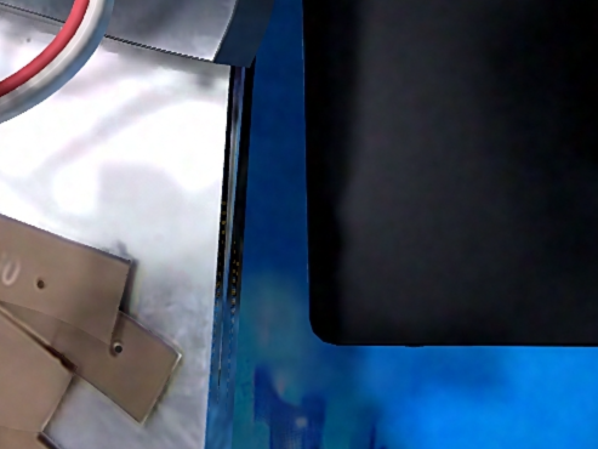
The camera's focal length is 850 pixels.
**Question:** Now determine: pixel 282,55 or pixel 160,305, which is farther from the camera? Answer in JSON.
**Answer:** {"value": "pixel 282,55"}

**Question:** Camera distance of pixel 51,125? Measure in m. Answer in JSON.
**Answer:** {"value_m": 0.354}

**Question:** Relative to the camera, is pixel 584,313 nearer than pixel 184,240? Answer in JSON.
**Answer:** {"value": false}

